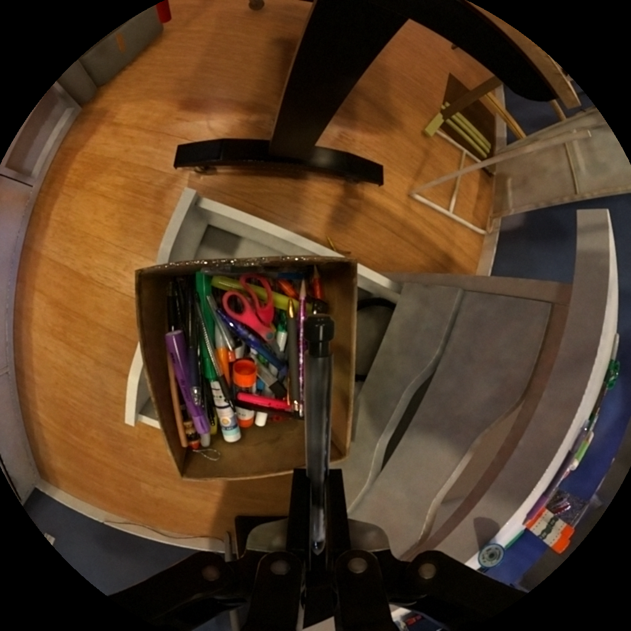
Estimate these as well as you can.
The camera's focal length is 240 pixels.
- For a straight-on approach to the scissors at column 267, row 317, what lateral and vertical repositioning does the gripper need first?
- 52 millimeters to the left; 36 millimeters up
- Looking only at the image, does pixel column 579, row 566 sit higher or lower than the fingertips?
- lower
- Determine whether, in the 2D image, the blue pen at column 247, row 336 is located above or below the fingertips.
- above
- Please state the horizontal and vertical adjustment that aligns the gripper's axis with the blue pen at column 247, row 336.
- 71 millimeters to the left; 19 millimeters up
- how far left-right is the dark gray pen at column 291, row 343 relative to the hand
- 27 millimeters to the left
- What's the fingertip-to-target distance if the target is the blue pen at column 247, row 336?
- 181 millimeters
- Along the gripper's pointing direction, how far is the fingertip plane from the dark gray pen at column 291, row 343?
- 180 millimeters
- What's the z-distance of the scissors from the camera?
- 256 millimeters
